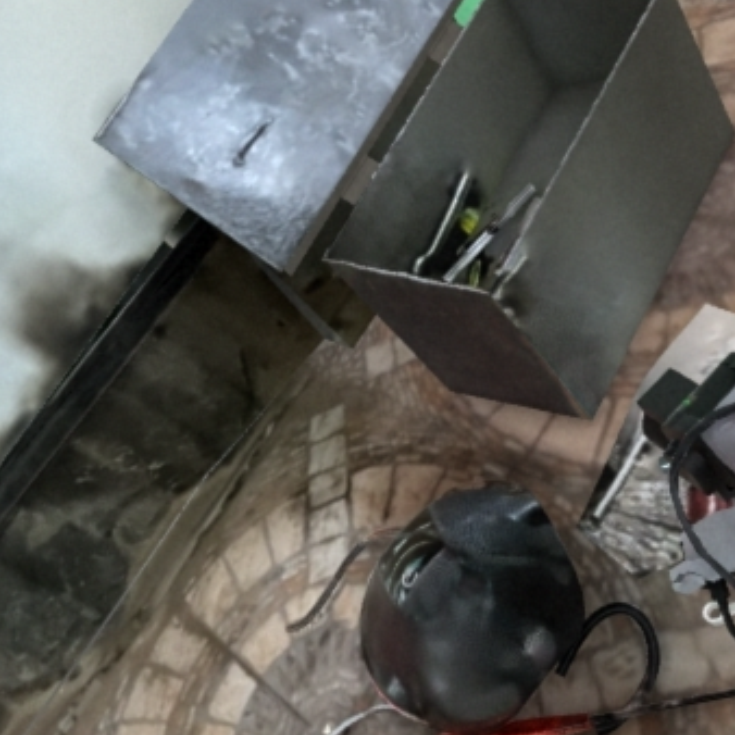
How much distance separates the camera from the dark metal toolbox at [642, 140]? [cm] Roughly is fine.
104

Out of the surface at [383, 38] and the black headlight at [449, 590], which one is the farther away?
surface at [383, 38]

how much deeper in the frame is the surface at [194, 481] than the surface at [401, 168]
[cm] Roughly is fine.
27

Let me know the depth of the surface at [551, 607]. [cm] Roughly is fine.
86

